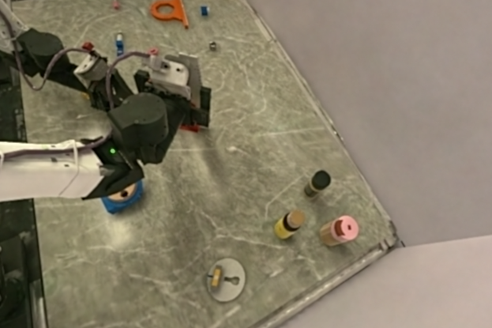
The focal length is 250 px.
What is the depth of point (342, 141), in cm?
76.7
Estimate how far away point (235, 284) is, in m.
0.528
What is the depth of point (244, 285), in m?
0.530
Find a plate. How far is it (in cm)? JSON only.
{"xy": [220, 266], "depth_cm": 51.9}
